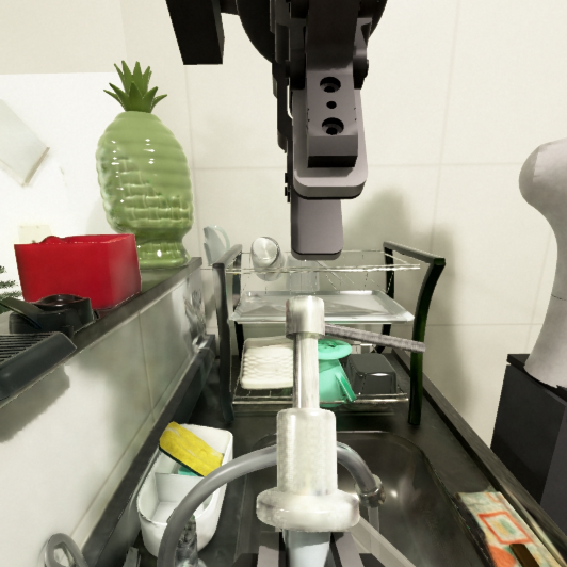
Looking at this photo, what's the depth of the green pineapple-shaped container seen at (140, 171)?
67.0 centimeters

depth of the black dish rack seen at (220, 273)
58.9 centimeters

How far is the soap pump seen at (304, 488) from where the picture was taken?
8.1 centimeters

Give me the range from the camera to the surface at (511, 431).
62.1 centimeters

From the camera's point of view, which is nearer: the surface at (74, 346) or the surface at (189, 68)?
the surface at (74, 346)

Checking: how far is the surface at (224, 140) from my camera right now?
87.2 centimeters

